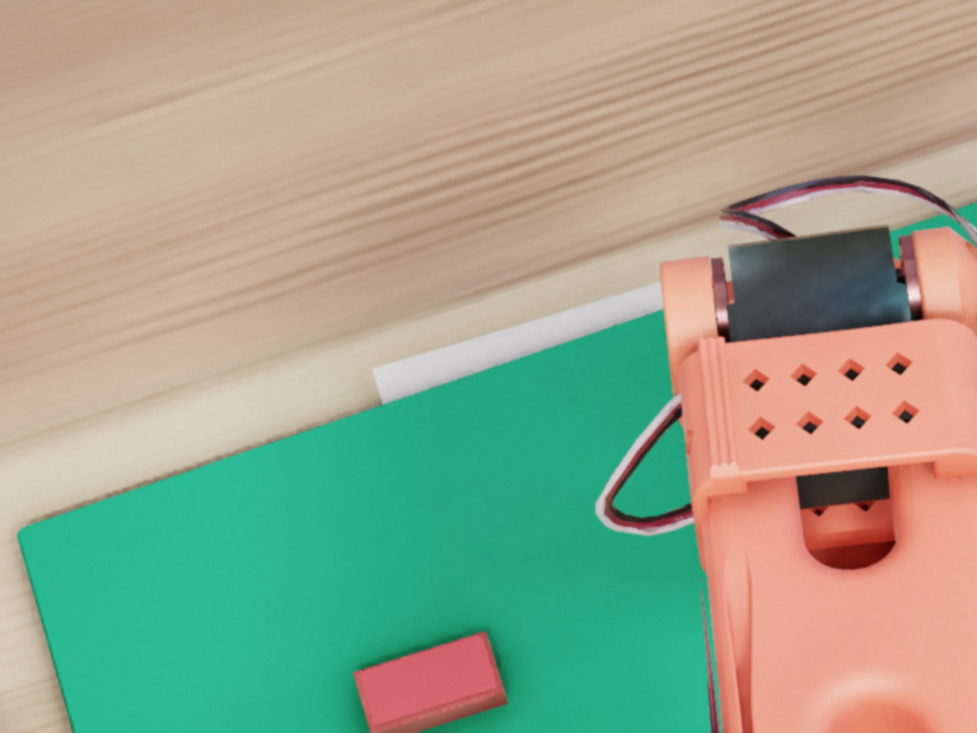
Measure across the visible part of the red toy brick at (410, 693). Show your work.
Physical size ~ 3.2 cm
Edges: (363, 708), (497, 667)
Size in the image = sqrt((497 - 363)**2 + (708 - 667)**2) = 140 px
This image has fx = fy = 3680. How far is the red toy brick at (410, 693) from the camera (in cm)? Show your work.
Depth = focal length * physical size / size in the image = 3680 * 3.2 / 140 = 84.1 cm
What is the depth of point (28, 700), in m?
0.866
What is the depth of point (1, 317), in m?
0.911
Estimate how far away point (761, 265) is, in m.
0.652
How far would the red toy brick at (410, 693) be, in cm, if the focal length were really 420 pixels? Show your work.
Depth = focal length * physical size / size in the image = 420 * 3.2 / 140 = 9.6 cm
